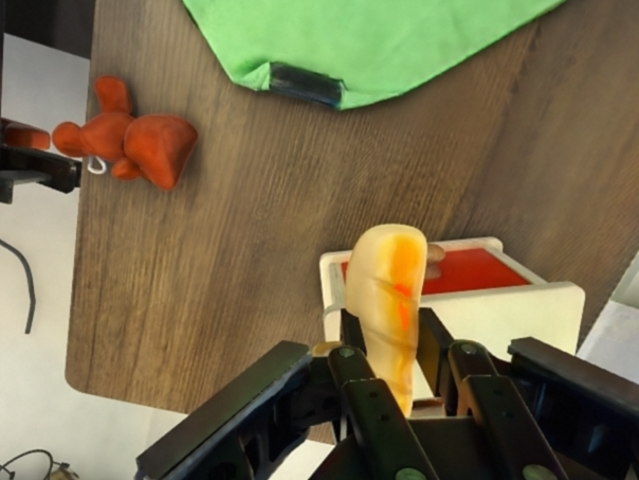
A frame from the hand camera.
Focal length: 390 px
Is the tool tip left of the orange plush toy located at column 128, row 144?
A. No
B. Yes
A
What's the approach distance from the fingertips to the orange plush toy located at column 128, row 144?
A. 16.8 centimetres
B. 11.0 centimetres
B
